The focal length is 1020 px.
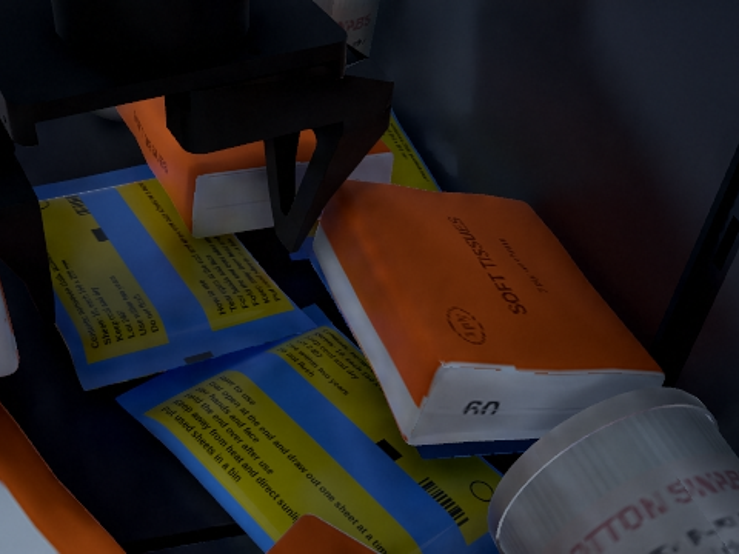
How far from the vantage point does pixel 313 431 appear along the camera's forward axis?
337mm

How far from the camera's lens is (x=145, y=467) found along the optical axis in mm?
335

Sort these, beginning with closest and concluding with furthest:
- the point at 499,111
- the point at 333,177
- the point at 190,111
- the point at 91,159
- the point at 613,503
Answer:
the point at 613,503
the point at 190,111
the point at 333,177
the point at 499,111
the point at 91,159

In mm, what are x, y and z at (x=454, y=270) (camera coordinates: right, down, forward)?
(29, -2, 340)

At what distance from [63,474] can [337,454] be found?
88mm

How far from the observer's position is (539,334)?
32.3 centimetres

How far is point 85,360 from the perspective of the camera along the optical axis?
34.8 cm

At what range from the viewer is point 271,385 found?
0.351m

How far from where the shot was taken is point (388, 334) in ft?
1.067

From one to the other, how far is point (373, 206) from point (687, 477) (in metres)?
0.147

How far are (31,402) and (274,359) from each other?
0.275 ft

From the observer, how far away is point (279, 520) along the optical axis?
309 mm

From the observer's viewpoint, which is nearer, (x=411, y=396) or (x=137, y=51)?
(x=137, y=51)

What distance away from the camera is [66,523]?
0.902 ft

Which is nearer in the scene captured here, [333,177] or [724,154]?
[724,154]

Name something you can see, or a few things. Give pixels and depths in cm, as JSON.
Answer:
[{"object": "orange tissue pack", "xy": [441, 357], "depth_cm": 29.8}]

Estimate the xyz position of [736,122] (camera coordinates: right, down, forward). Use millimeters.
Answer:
(106, -45, 294)

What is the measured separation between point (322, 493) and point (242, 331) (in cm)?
8.1
